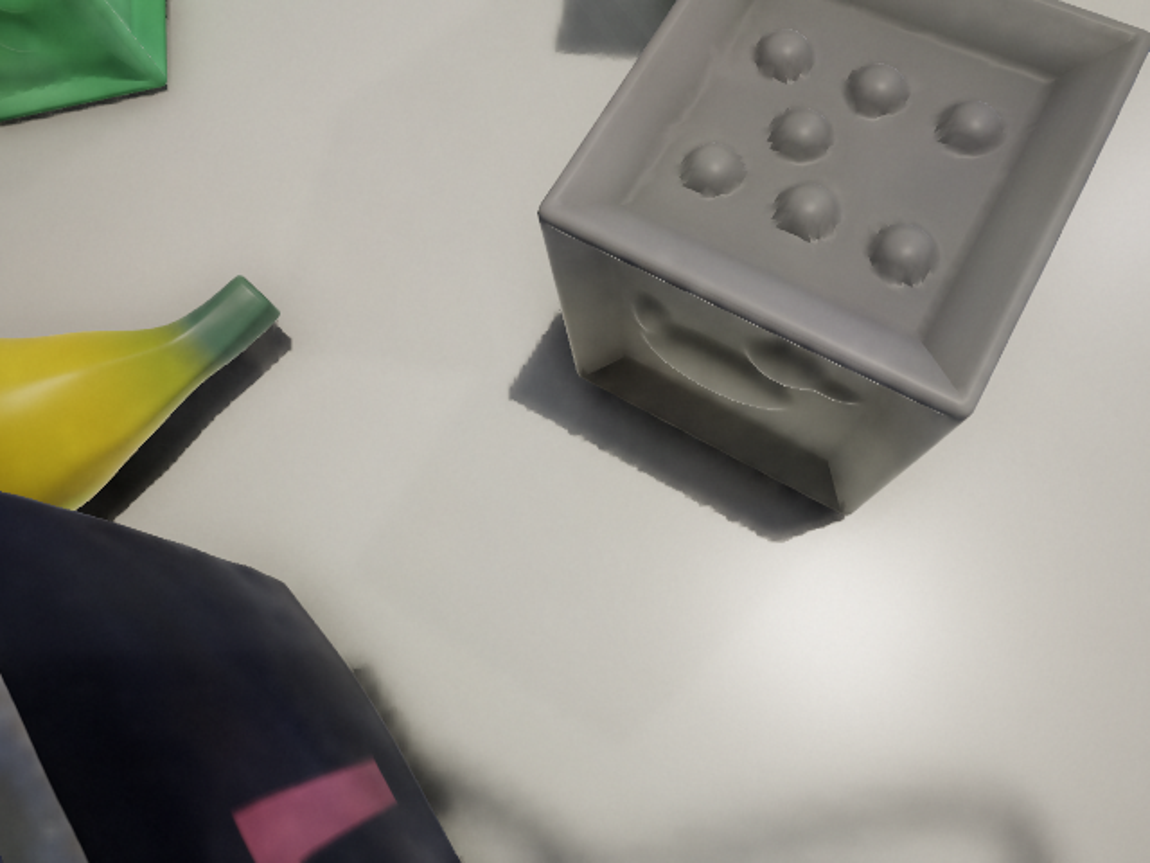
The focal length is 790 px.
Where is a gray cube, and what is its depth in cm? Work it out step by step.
Pixel: (870, 204)
Endpoints: (619, 84), (1033, 291)
Span in the image = √((1033 - 619)² + (291 - 84)²) = 463 px
Actual span ≈ 5.3 cm
Distance from the camera = focal length × actual span / span in the image = 790 × 5.3 / 463 = 9.0 cm
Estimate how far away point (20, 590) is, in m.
0.07
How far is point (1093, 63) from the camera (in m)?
0.10
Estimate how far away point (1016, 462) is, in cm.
13.3
